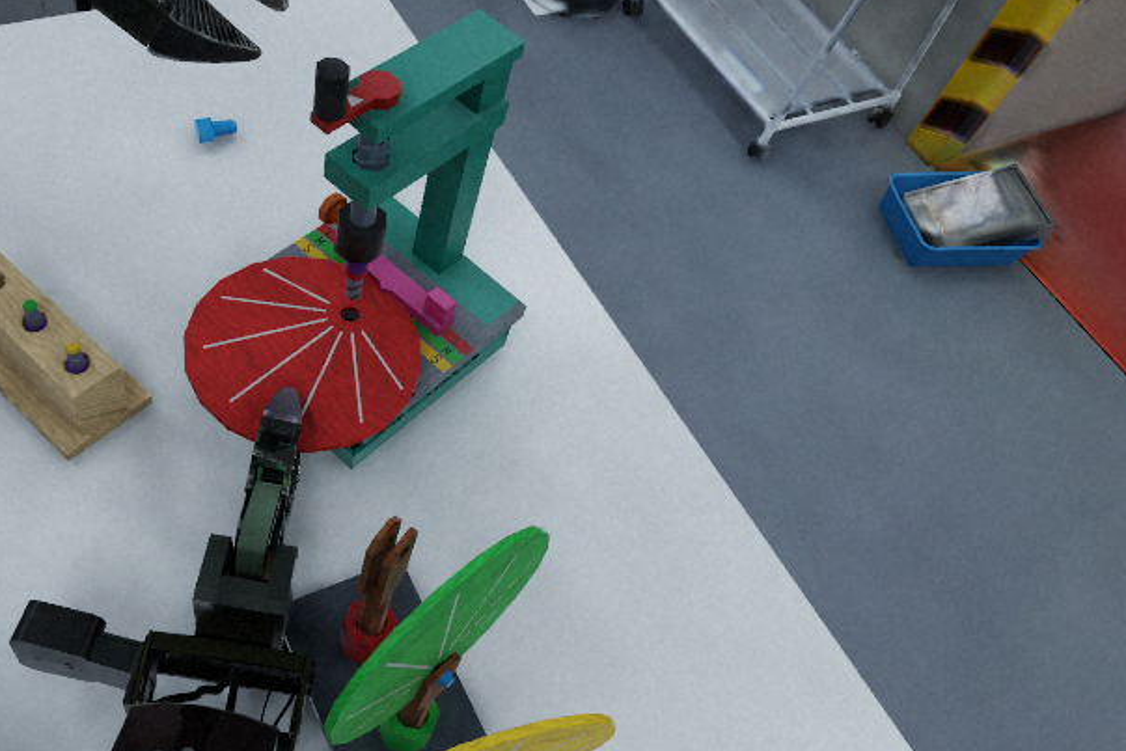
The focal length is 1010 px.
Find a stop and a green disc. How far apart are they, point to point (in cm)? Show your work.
Stop: pixel (433, 319), depth ≈ 76.2 cm
Green disc: pixel (461, 614), depth ≈ 49.3 cm
Gap in the image plane ≈ 17.0 cm
Depth gap = 76.2 - 49.3 = 26.9 cm
Straight-line distance = sqrt(gap in the image plane^2 + depth gap^2) = sqrt(17.0^2 + 26.9^2) = 31.8 cm
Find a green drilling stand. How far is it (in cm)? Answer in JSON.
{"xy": [412, 97], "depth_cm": 59.1}
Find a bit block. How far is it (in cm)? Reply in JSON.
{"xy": [40, 379], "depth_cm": 72.0}
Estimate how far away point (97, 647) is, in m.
0.585
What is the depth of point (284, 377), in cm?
71.9
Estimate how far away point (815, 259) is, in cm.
211.1
